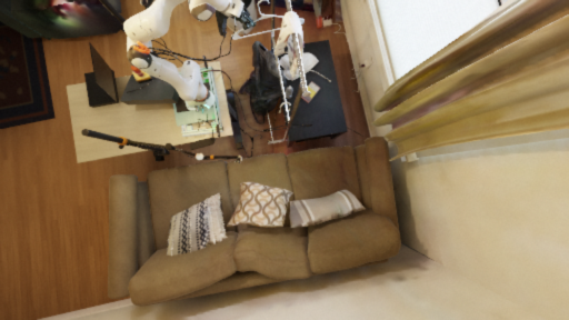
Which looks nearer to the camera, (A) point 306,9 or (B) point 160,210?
(B) point 160,210

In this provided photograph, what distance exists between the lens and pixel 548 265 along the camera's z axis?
41.08 inches

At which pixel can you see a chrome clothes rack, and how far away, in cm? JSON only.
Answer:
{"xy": [300, 66], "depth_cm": 92.6}

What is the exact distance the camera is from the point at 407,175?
2.017 metres

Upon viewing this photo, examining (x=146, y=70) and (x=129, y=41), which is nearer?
(x=129, y=41)

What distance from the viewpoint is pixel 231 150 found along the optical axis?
8.282 feet

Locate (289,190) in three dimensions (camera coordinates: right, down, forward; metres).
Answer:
(0.046, 0.280, 2.088)

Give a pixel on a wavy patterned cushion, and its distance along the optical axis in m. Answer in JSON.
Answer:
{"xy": [257, 202], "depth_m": 1.848}

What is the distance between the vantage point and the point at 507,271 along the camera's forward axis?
49.26 inches

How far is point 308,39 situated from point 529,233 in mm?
2518

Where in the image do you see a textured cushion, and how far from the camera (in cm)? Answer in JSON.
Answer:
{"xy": [192, 220], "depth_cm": 182.1}

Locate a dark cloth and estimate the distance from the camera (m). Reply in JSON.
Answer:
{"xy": [270, 92], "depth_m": 2.229}

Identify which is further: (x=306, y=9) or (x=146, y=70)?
(x=306, y=9)

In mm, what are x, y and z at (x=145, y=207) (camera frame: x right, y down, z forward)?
(-1196, 405, 1956)

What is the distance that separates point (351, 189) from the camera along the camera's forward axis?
2.093 meters

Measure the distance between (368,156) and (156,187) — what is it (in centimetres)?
187.0

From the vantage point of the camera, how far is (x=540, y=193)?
1.017 metres

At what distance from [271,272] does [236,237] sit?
0.396 meters

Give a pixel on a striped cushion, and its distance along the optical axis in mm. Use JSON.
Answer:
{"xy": [331, 208], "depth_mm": 1851}

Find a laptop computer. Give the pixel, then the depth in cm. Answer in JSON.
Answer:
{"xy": [105, 85], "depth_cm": 157.5}

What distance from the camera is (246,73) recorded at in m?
2.595

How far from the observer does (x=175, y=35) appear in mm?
2591

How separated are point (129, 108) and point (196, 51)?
1.165 metres
